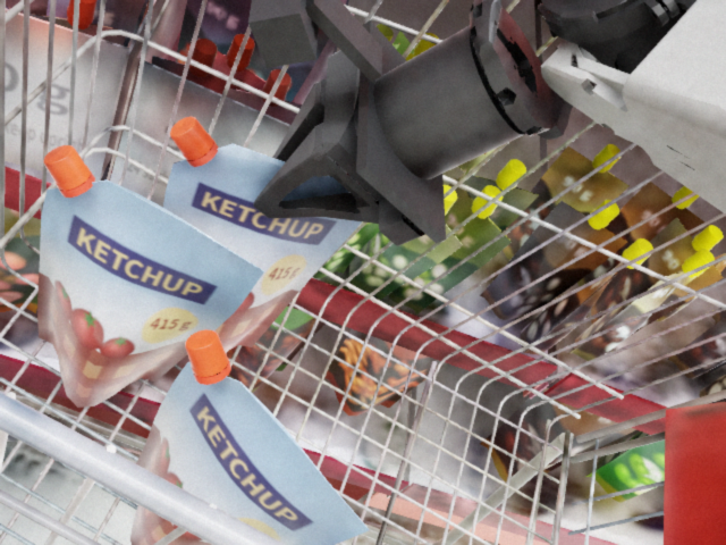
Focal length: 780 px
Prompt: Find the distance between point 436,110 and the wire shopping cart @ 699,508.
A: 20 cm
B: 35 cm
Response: B

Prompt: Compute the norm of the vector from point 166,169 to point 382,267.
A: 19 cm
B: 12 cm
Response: A

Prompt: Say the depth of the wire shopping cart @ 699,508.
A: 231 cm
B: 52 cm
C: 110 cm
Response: B

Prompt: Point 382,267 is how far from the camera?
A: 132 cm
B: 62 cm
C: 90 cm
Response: B

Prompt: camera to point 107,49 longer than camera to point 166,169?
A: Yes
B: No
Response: B

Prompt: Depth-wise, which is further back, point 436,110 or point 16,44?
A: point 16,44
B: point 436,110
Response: A

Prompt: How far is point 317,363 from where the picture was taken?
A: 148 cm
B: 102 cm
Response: B

